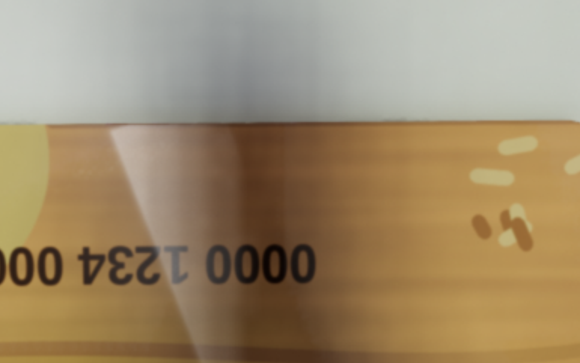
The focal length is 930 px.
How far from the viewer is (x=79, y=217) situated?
0.095 m

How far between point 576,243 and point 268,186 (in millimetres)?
33

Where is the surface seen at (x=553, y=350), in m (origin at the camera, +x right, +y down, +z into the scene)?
(0.028, 0.018, 0.100)

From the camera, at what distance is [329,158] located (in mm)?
97

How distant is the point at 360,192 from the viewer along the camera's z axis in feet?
0.320

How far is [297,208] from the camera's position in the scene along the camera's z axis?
0.097m

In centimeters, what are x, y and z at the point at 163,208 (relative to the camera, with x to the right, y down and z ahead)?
(-1.3, 0.3, 9.6)

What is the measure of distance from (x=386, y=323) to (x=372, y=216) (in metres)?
0.011

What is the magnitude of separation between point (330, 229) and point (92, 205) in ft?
0.082

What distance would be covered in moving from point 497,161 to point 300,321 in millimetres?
27

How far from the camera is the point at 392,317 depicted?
9.8 cm

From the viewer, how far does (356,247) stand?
0.098 metres

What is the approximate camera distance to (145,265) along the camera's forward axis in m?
0.096

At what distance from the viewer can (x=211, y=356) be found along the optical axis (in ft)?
0.318

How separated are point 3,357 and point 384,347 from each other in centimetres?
4.0

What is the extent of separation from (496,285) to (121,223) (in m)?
0.040

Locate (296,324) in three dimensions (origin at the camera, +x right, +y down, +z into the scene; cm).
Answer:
(0.1, 1.5, 9.7)

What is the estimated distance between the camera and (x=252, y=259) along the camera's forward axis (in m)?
0.097
